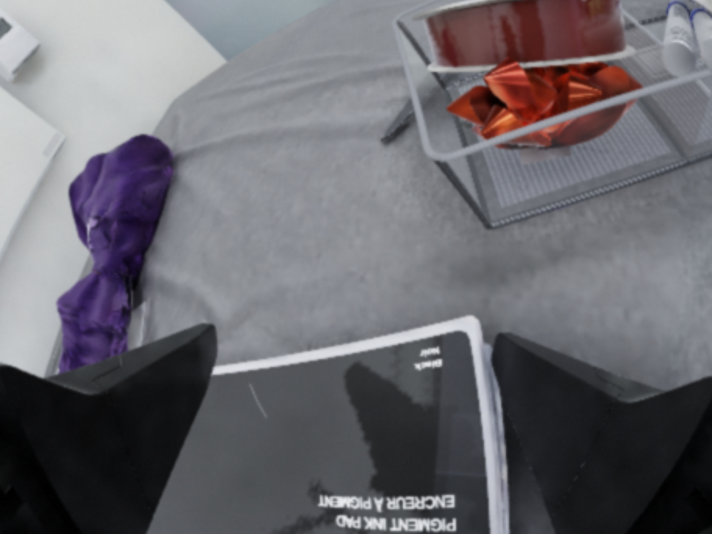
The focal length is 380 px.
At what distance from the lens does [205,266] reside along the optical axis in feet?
0.873

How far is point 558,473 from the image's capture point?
71 millimetres

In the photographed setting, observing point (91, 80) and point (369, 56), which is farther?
point (91, 80)

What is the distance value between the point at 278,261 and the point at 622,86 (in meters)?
0.201

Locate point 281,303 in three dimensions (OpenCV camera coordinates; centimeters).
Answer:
(-4.1, 2.1, 20.6)

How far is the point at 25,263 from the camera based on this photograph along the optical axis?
37.8 cm

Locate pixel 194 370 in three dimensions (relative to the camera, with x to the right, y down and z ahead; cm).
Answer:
(-4.1, 2.7, 8.7)

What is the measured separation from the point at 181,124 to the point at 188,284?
1.123 feet

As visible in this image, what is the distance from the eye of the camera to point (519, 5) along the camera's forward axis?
0.317 ft

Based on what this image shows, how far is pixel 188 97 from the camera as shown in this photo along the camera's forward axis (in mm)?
551

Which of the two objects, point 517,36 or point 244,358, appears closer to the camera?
point 517,36

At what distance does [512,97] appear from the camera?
0.112 m

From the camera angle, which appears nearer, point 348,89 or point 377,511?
point 377,511

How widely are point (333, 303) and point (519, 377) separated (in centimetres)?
11.1

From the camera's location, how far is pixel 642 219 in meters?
0.124

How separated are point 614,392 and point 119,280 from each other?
33.7 cm

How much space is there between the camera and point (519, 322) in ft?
0.448
